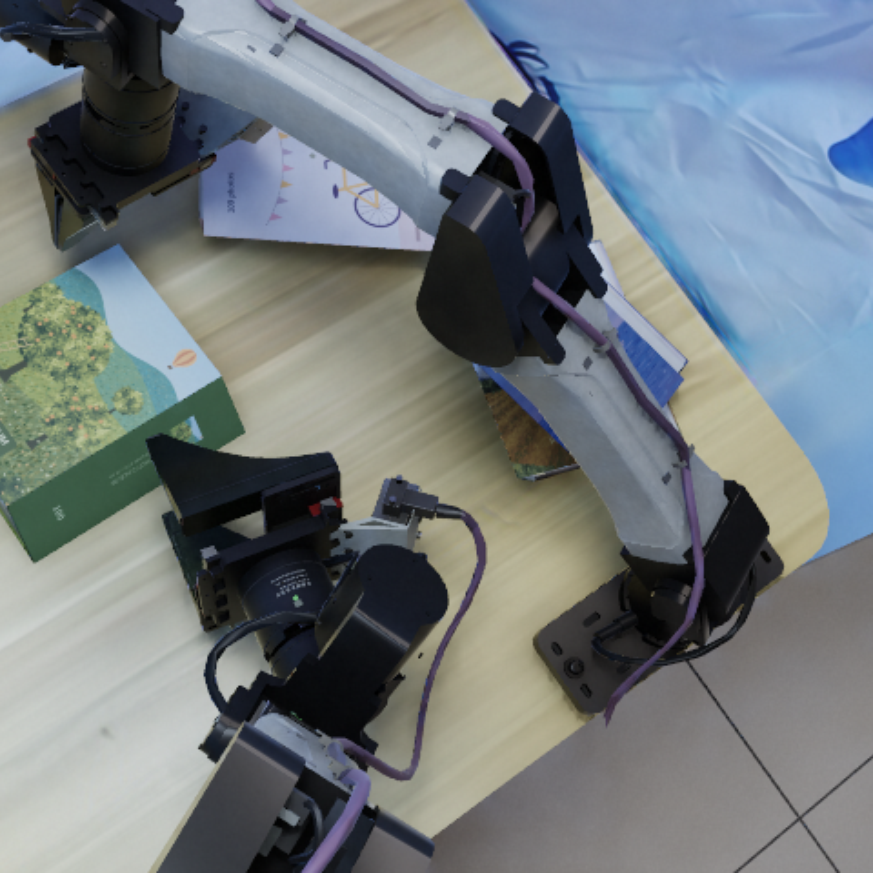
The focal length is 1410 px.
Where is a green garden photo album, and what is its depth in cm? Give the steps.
Pixel: (115, 359)
Endpoints: (17, 298), (141, 498)
Apparent size = √((141 − 17)² + (498 − 298)²) = 235 px
Real size ≈ 16.7 cm
Depth = focal length × real size / apparent size = 1410 × 16.7 / 235 = 100.2 cm
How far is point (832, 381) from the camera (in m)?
1.09
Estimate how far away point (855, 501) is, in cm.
113.7
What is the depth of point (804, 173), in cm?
100.6
